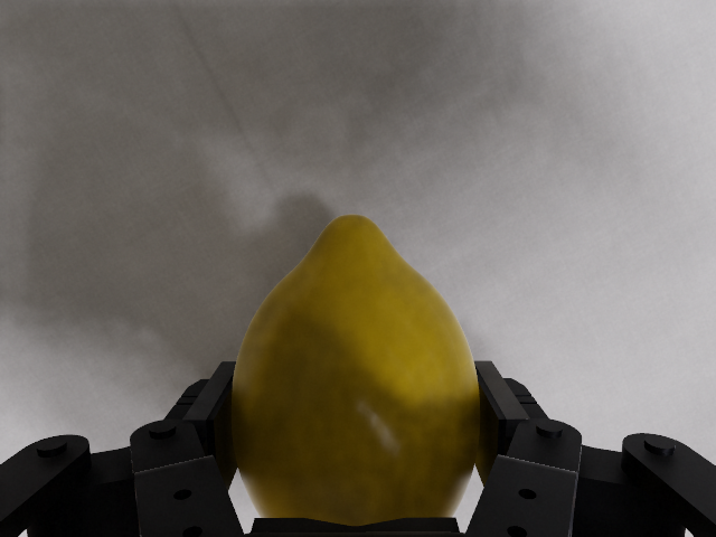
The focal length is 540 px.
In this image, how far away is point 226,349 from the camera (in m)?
0.196

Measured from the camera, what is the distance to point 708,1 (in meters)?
0.173

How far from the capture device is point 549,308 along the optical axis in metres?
0.192

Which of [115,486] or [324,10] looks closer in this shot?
[115,486]

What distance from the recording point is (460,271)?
0.623 feet

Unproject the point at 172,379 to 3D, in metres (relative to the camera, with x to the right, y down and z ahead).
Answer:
(-0.068, 0.041, 0.199)

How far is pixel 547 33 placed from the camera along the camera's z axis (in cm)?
17.5

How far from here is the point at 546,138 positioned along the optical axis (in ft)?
0.595

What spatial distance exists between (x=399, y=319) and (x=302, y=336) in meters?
0.021

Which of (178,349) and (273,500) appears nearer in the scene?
(273,500)

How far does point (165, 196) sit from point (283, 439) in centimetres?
10.8

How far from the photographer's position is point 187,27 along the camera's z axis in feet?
0.579

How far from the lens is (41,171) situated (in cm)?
18.6

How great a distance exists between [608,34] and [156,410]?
20.2 cm

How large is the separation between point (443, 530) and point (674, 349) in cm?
15.2

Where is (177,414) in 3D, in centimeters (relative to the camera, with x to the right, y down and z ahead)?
(-4.1, 3.3, 12.4)

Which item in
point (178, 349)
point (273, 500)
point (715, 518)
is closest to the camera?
point (715, 518)
